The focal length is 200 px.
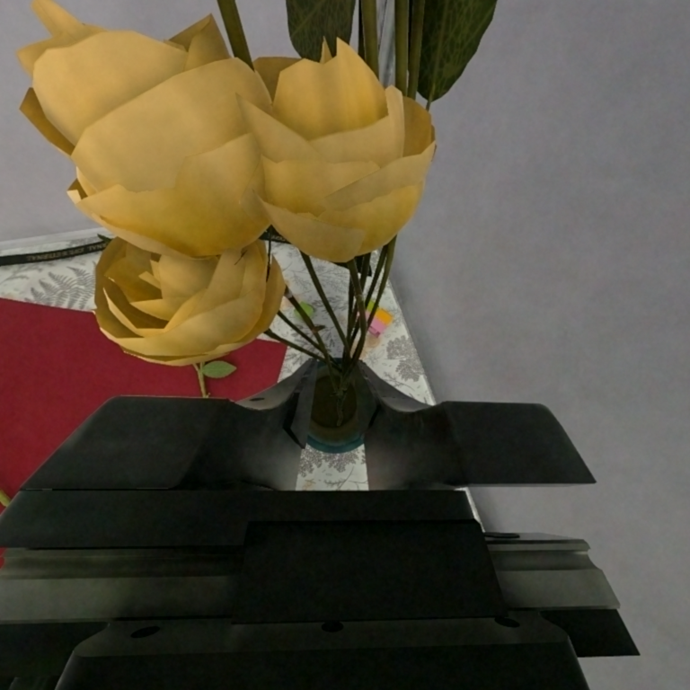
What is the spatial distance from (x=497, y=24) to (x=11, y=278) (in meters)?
0.78

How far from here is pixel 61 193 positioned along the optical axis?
353 millimetres

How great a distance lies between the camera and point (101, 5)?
0.22m

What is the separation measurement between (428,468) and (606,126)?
246 millimetres

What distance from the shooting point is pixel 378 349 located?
38.9 centimetres

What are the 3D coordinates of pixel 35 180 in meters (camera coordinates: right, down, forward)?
(-0.502, -0.268, 0.329)

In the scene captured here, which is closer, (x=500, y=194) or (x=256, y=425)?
(x=256, y=425)

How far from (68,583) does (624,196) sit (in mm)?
273

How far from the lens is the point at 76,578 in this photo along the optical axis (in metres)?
0.03

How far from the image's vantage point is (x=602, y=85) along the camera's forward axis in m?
0.13

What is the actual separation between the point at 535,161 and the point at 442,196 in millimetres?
121

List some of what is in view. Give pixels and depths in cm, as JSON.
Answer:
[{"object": "yellow flowers", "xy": [288, 169], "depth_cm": 3.3}]

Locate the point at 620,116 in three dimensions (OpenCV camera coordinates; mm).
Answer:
(172, -143, 127)

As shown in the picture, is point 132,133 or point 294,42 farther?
point 294,42

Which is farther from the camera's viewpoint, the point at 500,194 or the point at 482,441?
the point at 500,194

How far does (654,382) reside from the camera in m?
0.14

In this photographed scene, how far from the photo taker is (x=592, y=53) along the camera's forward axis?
13.1cm

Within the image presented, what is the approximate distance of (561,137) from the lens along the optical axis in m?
0.15
